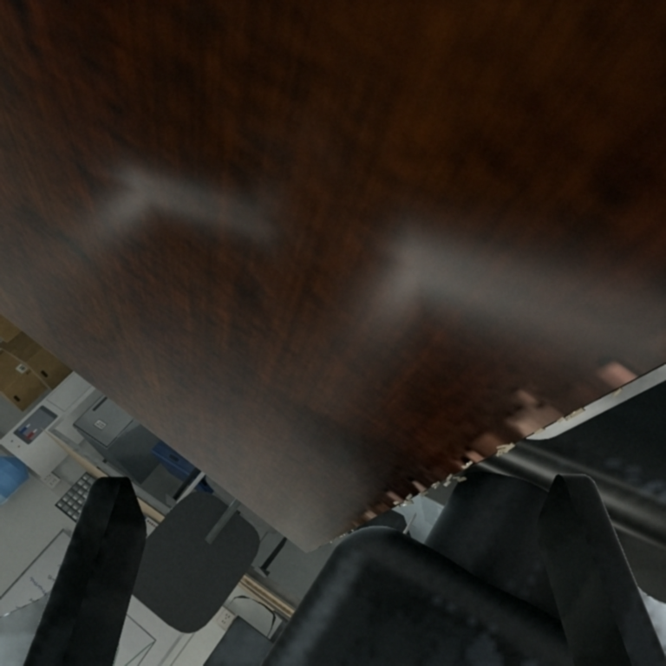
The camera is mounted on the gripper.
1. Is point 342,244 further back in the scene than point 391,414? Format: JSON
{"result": false}
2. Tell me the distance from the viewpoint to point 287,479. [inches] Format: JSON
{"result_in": 6.9}
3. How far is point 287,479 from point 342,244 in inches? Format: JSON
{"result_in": 4.6}
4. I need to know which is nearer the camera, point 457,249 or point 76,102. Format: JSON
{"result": "point 457,249"}
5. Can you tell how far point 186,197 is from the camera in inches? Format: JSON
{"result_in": 3.5}
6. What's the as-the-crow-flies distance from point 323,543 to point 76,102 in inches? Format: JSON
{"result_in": 6.6}
